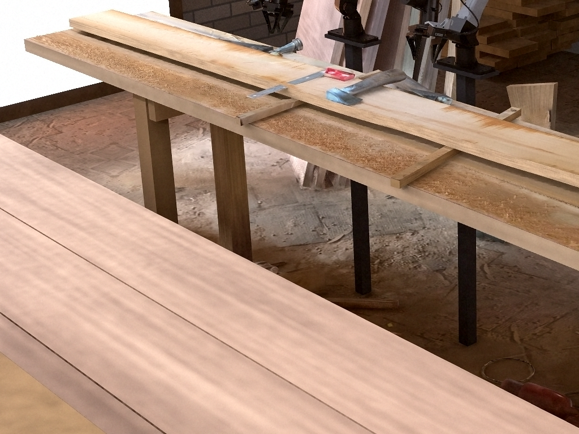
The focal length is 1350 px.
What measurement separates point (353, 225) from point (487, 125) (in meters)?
1.286

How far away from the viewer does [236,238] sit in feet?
15.574

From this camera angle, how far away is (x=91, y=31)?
4.962m

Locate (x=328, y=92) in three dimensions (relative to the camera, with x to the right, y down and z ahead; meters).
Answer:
(0.114, -0.363, 3.922)

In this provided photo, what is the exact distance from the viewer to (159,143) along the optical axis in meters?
4.509

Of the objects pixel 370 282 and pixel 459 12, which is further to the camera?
pixel 370 282

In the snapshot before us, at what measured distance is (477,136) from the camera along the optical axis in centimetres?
356.1

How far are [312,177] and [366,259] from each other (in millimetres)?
937

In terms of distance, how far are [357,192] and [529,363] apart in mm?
883

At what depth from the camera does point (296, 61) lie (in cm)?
432.4

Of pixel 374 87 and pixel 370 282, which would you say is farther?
pixel 370 282

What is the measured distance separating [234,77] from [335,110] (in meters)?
0.498

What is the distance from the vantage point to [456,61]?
4159 millimetres

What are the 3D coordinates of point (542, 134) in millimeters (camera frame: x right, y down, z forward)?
(665, -216, 3541)

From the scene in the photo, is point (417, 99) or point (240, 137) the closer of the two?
point (417, 99)

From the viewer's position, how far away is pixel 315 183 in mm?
5723

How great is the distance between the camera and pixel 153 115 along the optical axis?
14.479 feet
